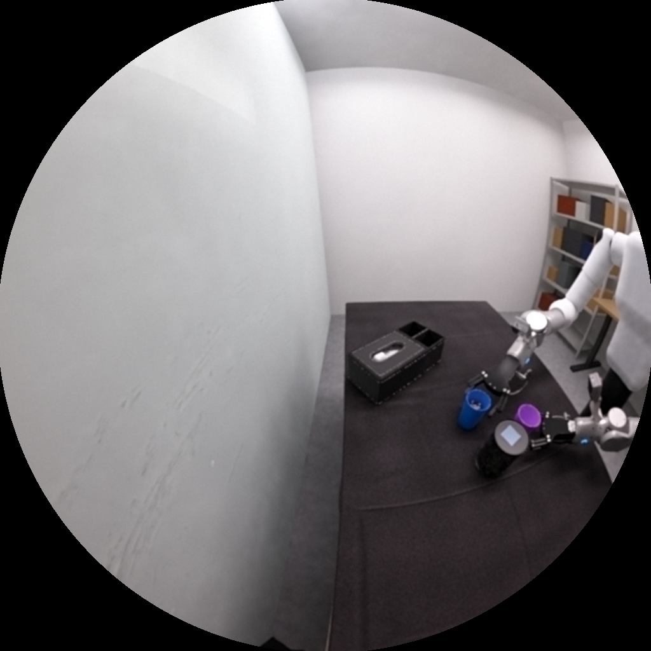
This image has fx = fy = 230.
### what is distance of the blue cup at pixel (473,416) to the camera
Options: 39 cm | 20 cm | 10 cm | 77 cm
39 cm

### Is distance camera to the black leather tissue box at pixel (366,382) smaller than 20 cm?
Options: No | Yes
No

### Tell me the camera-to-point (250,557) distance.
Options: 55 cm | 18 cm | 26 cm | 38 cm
38 cm

